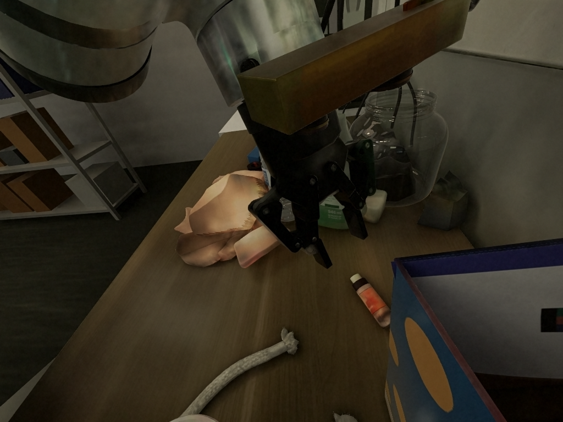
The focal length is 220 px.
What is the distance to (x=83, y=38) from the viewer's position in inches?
4.45

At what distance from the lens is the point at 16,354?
107.6cm

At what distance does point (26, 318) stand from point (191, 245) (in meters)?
1.572

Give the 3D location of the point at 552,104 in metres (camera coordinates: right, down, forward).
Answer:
(0.300, -0.118, 0.248)

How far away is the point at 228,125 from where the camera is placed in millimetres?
1070

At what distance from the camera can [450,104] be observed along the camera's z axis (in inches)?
16.86

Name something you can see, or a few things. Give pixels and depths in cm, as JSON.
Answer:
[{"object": "orange cylinder", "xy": [360, 284], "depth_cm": 31.4}, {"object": "clear jar", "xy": [395, 118], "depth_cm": 36.8}, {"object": "thick white rope", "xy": [224, 378], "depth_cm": 25.4}]

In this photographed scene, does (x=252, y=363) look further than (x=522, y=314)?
Yes

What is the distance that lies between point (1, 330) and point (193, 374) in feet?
5.648

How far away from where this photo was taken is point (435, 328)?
0.222 ft

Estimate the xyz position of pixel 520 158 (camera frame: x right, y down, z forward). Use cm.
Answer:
(31.0, -6.8, 29.0)

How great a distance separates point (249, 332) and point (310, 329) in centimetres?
8.3

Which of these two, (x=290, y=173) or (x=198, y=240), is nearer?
(x=290, y=173)

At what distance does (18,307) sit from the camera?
1.299 metres

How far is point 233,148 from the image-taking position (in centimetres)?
83.0

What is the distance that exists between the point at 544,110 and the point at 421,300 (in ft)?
1.143

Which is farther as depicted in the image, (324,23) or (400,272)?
(324,23)

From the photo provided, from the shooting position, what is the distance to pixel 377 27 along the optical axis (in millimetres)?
102
